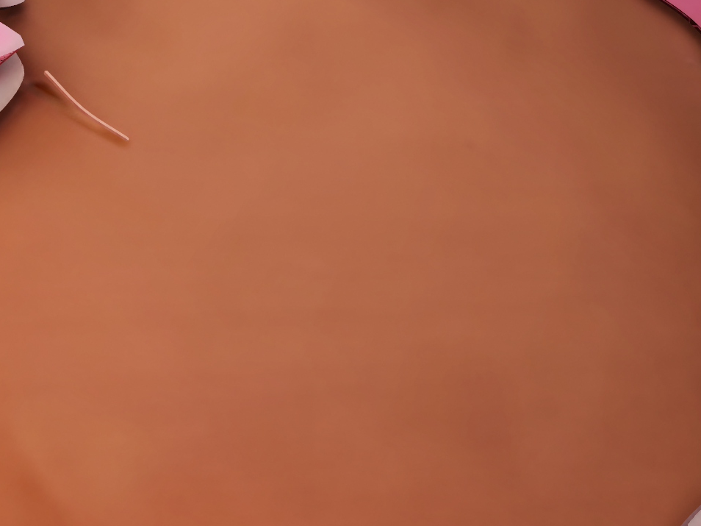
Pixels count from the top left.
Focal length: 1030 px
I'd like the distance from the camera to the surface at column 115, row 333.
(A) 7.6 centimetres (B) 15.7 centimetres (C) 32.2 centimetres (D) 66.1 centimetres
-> (B)
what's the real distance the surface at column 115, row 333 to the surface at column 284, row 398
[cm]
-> 2.8 centimetres
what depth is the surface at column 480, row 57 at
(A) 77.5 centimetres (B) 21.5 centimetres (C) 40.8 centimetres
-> (B)
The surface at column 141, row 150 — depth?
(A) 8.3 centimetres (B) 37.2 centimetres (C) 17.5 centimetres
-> (C)
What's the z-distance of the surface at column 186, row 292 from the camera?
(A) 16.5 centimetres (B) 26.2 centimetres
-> (A)
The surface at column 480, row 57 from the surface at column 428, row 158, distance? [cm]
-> 3.2 centimetres
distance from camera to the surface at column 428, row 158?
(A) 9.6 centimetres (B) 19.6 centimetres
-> (B)
